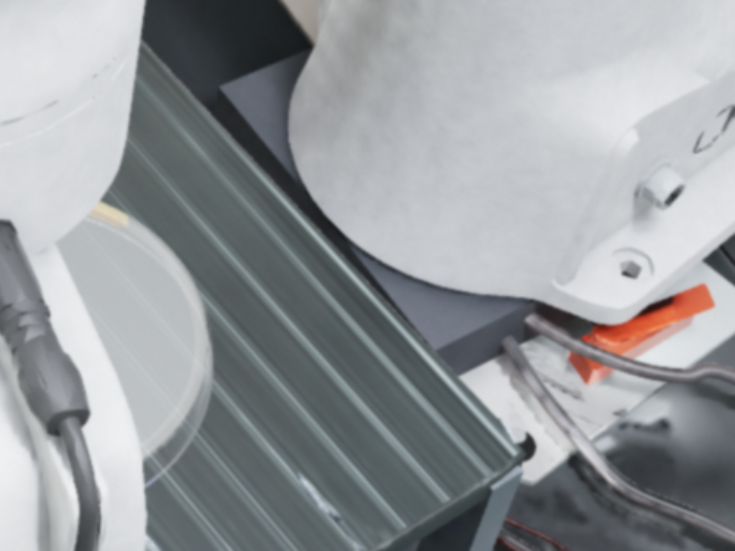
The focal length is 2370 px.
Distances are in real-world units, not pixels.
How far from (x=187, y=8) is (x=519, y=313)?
0.680 ft

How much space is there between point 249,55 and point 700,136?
7.71 inches

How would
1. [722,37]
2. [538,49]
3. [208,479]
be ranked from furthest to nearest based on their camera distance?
[722,37] → [538,49] → [208,479]

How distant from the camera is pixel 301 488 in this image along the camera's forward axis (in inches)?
25.87

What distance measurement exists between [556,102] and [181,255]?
0.535 ft

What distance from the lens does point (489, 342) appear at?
870mm

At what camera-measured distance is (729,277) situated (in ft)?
3.063

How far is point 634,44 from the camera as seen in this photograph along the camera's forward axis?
0.794 metres

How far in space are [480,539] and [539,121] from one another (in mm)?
170

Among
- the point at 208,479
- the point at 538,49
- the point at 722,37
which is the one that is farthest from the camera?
the point at 722,37

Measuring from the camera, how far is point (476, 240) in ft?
2.776

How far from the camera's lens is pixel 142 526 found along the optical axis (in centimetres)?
47.4

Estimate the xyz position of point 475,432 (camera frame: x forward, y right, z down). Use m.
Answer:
(0.678, 0.031, 0.045)

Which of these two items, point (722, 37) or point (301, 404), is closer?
point (301, 404)

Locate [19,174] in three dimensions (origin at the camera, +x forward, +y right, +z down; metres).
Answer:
(0.454, -0.066, -0.019)

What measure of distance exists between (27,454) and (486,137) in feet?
1.260

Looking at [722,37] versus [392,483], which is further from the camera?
[722,37]

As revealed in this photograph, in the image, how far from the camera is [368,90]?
83.4 centimetres

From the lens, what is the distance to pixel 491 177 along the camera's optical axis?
0.826m

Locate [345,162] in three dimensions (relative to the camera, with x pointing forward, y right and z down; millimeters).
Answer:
(857, -8, -41)

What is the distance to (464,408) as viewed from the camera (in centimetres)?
68.3

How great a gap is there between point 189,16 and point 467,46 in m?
0.212
